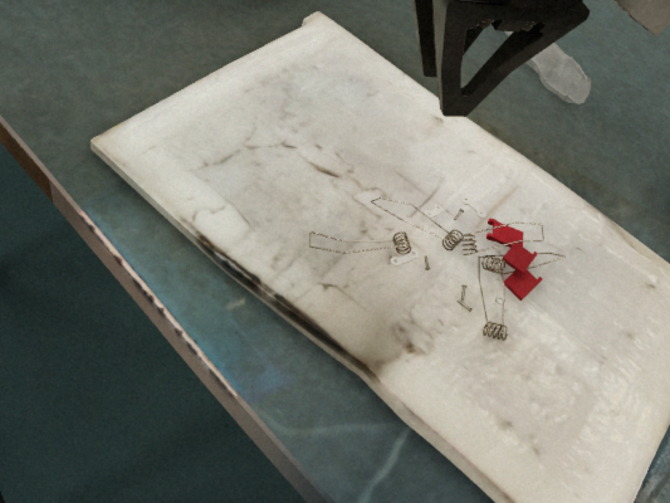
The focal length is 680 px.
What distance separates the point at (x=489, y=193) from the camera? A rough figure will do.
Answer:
20 inches
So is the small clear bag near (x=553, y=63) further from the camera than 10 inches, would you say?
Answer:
Yes
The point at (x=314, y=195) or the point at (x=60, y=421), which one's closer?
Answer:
The point at (x=314, y=195)
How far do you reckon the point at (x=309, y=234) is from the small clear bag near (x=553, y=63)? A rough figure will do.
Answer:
13 inches
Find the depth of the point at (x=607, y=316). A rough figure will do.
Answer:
18 inches
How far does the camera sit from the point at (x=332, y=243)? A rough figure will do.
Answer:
17 inches
